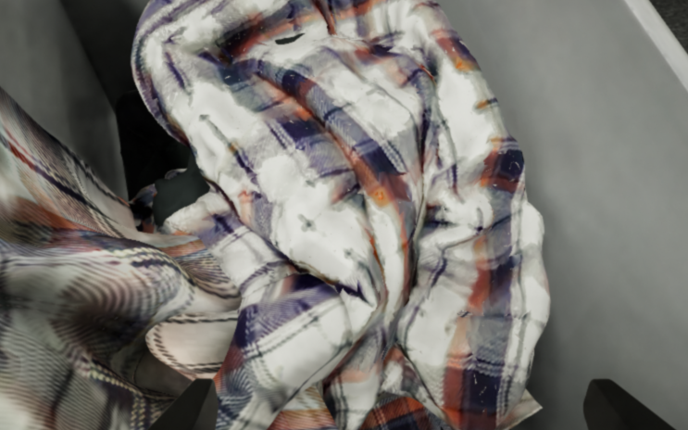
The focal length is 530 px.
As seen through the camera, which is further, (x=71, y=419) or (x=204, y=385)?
(x=71, y=419)

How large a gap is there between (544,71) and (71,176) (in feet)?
1.091

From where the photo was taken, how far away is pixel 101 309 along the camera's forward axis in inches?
10.26

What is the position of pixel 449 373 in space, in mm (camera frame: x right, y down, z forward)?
(66, 99, 332)

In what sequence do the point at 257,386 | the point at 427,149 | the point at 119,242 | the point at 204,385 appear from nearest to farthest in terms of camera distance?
1. the point at 204,385
2. the point at 119,242
3. the point at 257,386
4. the point at 427,149

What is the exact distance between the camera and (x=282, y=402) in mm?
310

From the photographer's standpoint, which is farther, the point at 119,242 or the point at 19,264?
the point at 119,242

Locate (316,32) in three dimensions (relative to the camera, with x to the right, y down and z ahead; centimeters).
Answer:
(-2.7, -17.7, 51.8)

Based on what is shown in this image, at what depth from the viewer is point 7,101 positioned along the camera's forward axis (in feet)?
0.934

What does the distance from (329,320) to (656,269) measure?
208 millimetres

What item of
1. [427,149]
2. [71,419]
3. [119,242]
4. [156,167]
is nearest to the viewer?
[71,419]

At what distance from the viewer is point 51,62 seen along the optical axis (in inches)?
17.89

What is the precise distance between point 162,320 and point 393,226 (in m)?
0.155

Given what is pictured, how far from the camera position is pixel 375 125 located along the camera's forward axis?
0.384 m

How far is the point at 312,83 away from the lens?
398mm

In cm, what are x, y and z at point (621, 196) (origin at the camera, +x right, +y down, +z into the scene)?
(18.3, -1.2, 34.8)

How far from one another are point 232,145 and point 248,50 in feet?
0.413

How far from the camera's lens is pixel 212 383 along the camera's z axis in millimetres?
118

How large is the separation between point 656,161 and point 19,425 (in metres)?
0.343

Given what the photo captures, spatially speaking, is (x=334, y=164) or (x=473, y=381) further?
(x=334, y=164)

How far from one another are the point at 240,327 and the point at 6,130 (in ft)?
0.535

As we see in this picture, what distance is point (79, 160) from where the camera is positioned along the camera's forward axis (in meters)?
0.345

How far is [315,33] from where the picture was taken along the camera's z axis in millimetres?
517
